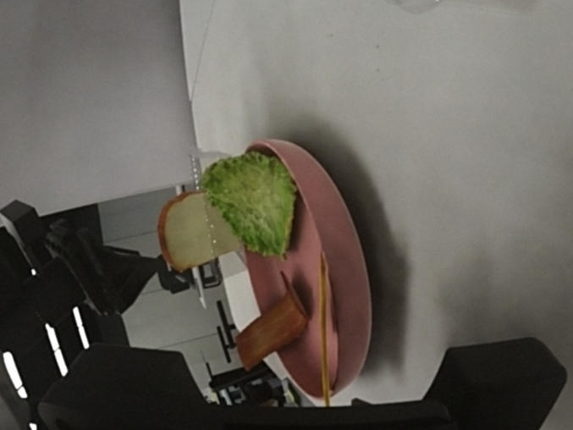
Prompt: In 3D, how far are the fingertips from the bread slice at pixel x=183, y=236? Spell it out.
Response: Thirteen inches

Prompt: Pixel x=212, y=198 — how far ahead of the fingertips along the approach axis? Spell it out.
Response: Eight inches

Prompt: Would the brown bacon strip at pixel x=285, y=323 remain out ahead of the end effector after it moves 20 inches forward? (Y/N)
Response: N

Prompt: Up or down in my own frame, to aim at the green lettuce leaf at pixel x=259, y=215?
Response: Up

